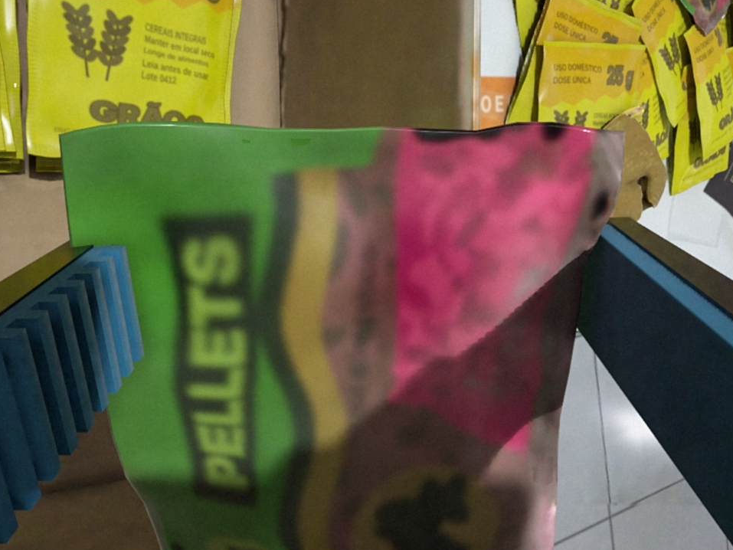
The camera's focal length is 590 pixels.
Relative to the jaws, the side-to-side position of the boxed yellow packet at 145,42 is 9 centimetres to the left.
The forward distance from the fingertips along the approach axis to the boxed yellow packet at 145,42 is 18 centimetres.
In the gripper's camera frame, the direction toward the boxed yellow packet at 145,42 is up.
